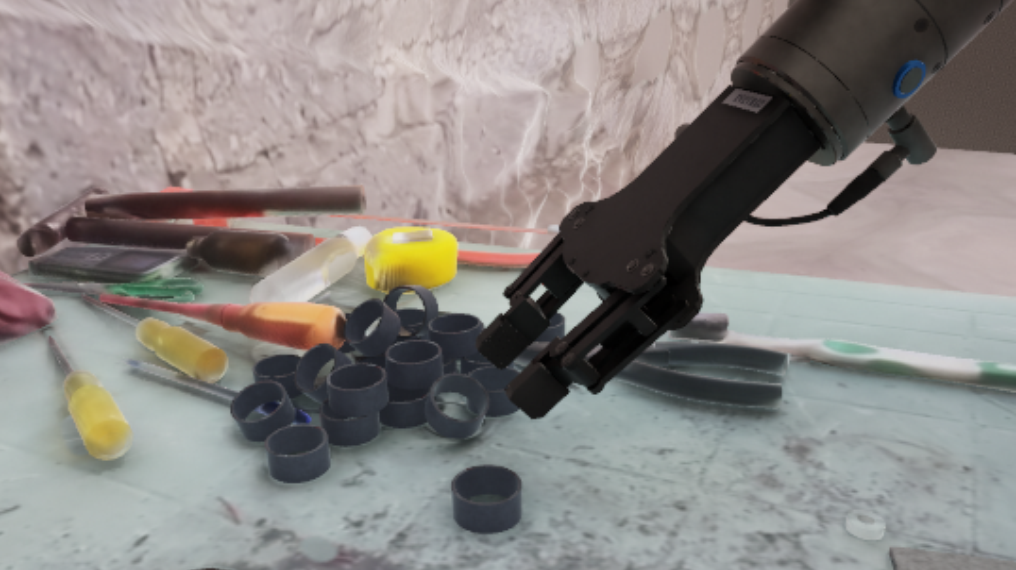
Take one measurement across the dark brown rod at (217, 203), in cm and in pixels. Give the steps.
Actual span ≈ 24.0 cm
Edge pixels: (85, 208), (366, 199)
Span in the image = √((366 − 85)² + (208 − 199)²) = 281 px
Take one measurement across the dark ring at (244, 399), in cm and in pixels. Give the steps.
Actual span ≈ 2.9 cm
Edge pixels: (237, 424), (288, 394)
Span in the image = √((288 − 237)² + (424 − 394)²) = 59 px
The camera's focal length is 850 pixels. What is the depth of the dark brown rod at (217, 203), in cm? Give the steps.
Depth = focal length × actual span / span in the image = 850 × 24.0 / 281 = 72.6 cm
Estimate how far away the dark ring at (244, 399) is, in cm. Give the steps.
Depth = focal length × actual span / span in the image = 850 × 2.9 / 59 = 41.8 cm
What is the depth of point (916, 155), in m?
0.344
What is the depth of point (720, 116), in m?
0.334
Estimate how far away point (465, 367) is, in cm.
46.3
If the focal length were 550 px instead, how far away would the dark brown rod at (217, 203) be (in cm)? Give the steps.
Depth = focal length × actual span / span in the image = 550 × 24.0 / 281 = 47.0 cm
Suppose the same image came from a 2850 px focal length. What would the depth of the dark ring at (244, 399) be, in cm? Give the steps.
Depth = focal length × actual span / span in the image = 2850 × 2.9 / 59 = 140.1 cm
